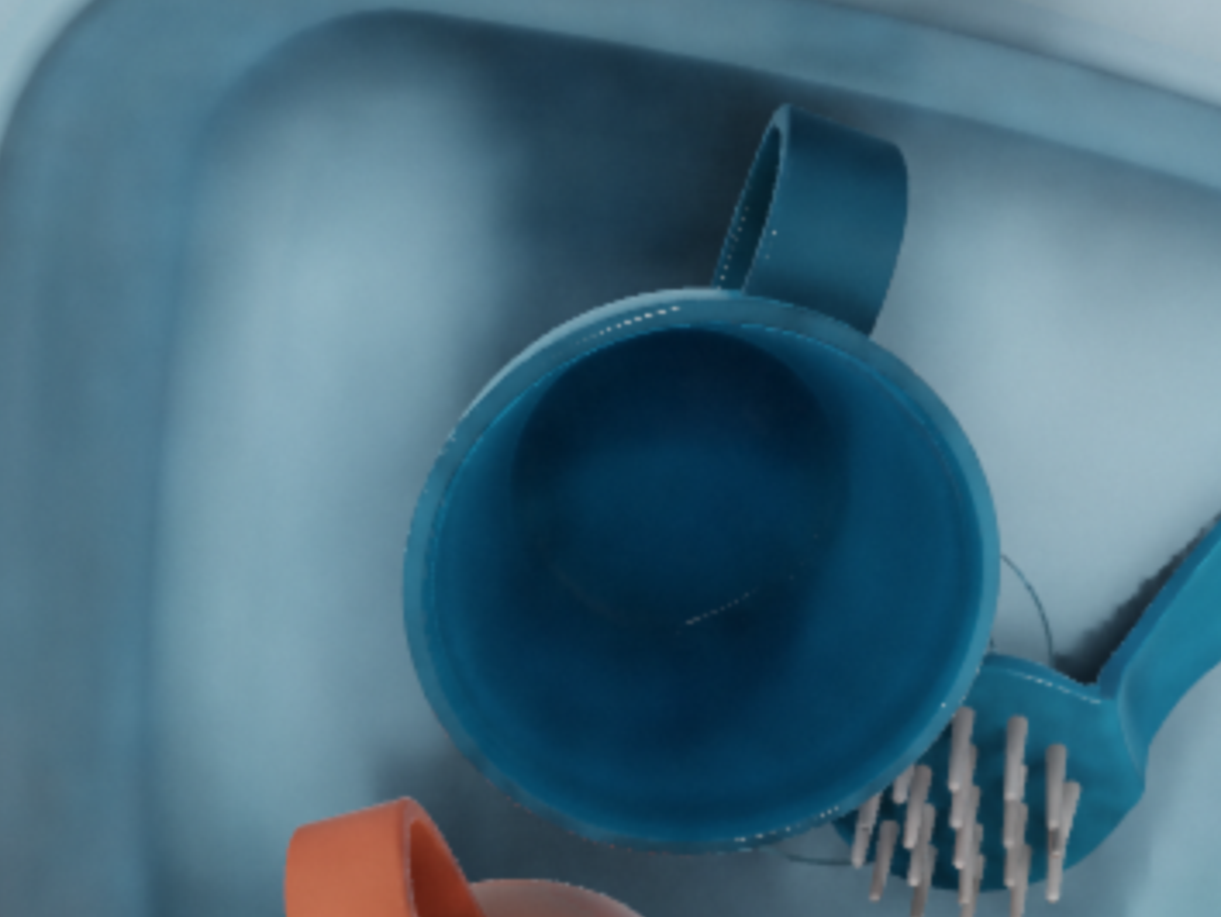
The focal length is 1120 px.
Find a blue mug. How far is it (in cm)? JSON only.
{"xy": [763, 553], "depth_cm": 14.2}
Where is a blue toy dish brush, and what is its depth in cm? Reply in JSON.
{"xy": [1046, 732], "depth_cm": 13.0}
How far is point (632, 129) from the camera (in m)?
0.13
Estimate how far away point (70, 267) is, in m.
0.10
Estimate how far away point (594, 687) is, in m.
0.13
